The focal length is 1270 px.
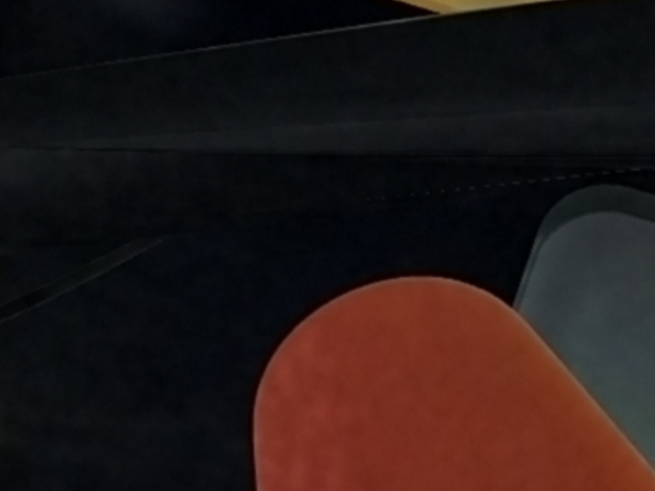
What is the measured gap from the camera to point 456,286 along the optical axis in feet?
0.755

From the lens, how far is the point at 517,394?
194mm

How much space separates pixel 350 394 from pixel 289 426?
1.4 cm

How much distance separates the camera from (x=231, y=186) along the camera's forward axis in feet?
0.113

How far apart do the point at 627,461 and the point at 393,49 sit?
0.536 feet

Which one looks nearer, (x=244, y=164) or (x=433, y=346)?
(x=244, y=164)

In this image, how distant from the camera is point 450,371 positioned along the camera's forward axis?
20.0 centimetres

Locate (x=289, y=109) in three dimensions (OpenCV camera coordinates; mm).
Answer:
(-1, -3, 32)

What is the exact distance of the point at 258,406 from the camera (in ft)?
0.760

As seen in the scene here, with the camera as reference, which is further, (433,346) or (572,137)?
(433,346)

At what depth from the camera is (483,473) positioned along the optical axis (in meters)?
0.175

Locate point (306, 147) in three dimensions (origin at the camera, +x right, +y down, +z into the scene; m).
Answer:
(-0.001, -0.002, 0.032)

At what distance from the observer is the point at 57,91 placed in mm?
34

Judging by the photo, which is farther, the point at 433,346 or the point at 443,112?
the point at 433,346

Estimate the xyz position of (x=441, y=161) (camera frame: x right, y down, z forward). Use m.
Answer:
(0.003, -0.002, 0.033)

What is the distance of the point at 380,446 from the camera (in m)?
0.188

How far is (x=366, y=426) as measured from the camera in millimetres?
194

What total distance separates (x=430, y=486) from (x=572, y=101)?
15.0 cm
